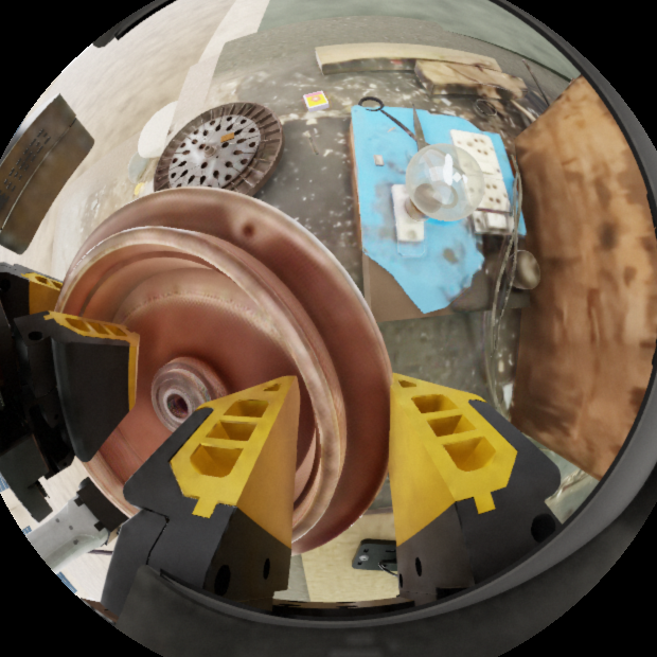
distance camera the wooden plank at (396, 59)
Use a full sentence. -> The scene depth at the wooden plank at (396, 59) is 22.4 cm.
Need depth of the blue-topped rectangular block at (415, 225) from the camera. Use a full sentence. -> The z-distance from the camera to the blue-topped rectangular block at (415, 225) is 20.6 cm.
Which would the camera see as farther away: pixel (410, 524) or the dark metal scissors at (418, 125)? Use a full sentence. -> Of the pair pixel (410, 524) and the dark metal scissors at (418, 125), the one farther out is the dark metal scissors at (418, 125).
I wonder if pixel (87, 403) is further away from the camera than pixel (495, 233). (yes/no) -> No
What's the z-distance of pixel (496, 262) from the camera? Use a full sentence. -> The camera is separated from pixel (496, 262) by 21.6 cm.
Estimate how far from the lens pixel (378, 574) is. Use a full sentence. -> In this image, the depth of pixel (378, 574) is roughly 26.6 cm.
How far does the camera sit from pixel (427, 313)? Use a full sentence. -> Pixel (427, 313) lies at roughly 21.8 cm from the camera.
